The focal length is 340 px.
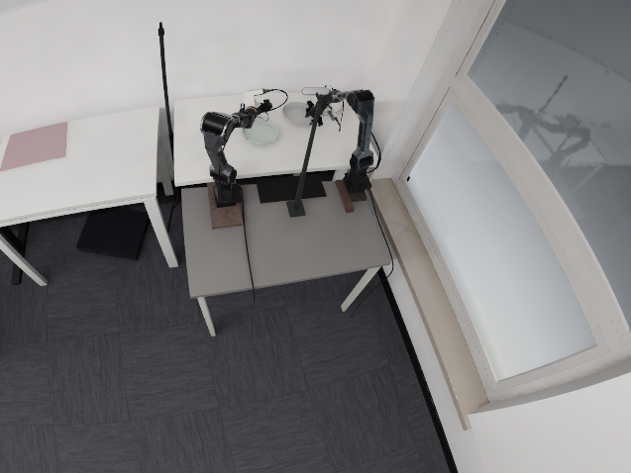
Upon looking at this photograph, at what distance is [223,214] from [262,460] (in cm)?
125.9

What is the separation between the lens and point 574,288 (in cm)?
100.4

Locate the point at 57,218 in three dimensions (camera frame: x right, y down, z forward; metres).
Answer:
(-1.811, -0.124, 1.925)

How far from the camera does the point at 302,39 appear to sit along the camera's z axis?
1.559 meters

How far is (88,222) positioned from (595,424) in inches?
109.78

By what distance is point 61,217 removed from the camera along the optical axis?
1.936 meters

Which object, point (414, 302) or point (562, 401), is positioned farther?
point (414, 302)

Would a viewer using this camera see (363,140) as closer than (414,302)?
Yes

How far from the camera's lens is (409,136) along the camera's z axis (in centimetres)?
185.6

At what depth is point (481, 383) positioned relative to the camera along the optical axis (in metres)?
1.539

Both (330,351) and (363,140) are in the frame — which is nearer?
(363,140)

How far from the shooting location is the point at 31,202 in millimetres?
1179

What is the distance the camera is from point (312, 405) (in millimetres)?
1697

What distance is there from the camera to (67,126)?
143.3 centimetres

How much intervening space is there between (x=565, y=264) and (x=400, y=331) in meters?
1.145

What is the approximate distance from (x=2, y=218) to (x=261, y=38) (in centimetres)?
152.8

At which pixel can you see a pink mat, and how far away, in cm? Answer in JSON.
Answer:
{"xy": [35, 150], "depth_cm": 131.0}

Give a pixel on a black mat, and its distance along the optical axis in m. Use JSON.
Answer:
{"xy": [280, 187], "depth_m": 1.523}

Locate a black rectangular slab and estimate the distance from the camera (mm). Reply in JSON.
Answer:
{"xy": [103, 238], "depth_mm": 1874}

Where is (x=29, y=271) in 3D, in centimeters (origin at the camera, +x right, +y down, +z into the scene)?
(-168.2, 21.0, 150.6)
